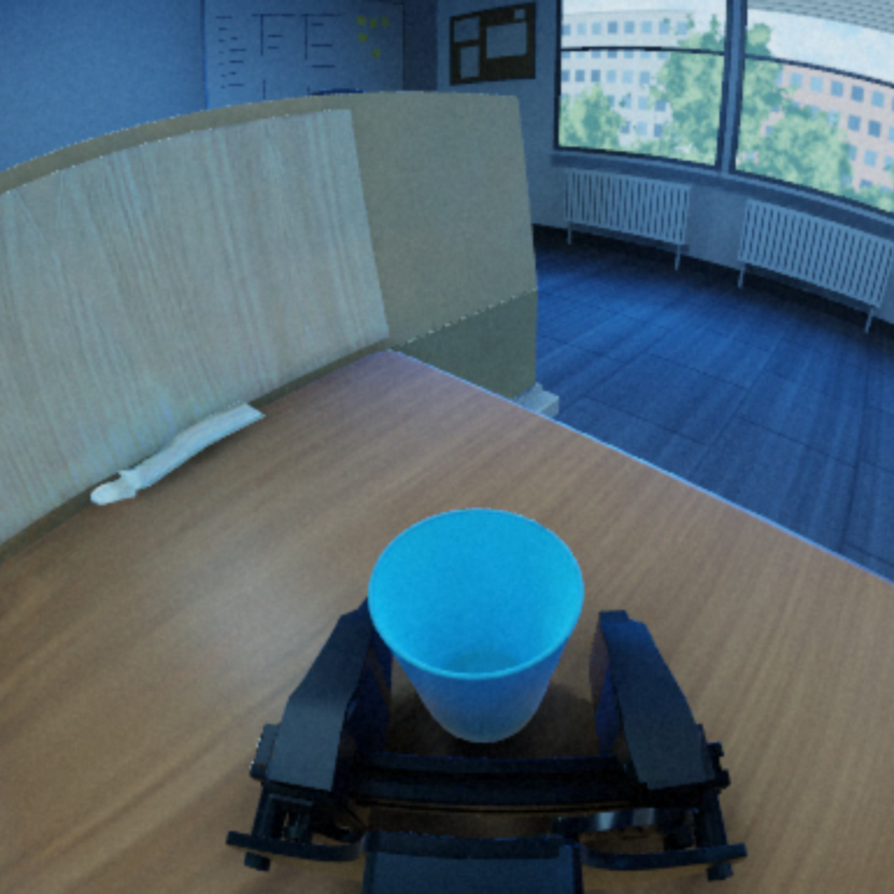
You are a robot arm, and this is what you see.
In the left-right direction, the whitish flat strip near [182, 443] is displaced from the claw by 161 millimeters to the left.
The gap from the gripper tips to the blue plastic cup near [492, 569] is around 17 millimeters.
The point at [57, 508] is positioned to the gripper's left.
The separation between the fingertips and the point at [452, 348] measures 277 millimeters.
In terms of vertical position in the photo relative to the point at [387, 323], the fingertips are further down.
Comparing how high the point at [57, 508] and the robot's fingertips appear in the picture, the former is higher.
